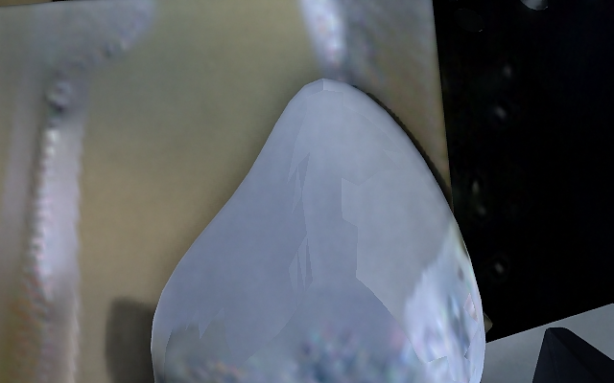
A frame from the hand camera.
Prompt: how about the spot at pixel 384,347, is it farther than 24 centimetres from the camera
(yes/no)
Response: no

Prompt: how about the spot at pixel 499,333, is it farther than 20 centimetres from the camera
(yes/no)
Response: yes

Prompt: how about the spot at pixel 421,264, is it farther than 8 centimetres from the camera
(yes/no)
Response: yes

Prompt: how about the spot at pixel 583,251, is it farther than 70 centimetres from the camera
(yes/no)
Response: no

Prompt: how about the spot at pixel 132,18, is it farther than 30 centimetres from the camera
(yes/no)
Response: no

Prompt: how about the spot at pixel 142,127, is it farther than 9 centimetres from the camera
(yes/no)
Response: yes

